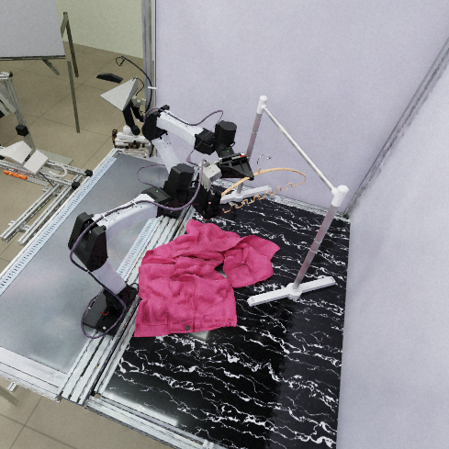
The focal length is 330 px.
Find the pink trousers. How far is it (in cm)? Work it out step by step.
Pixel: (168, 299)
Edge pixels: (138, 276), (252, 284)
Size in the image = sqrt((252 - 138)^2 + (284 - 276)^2) = 114 px
Actual size: about 44.6 cm
Distance from the camera = focal length * actual size / size in the image = 330 * 44.6 / 114 = 129.1 cm
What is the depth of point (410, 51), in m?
1.113
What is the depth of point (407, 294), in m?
0.871
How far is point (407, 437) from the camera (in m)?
0.688
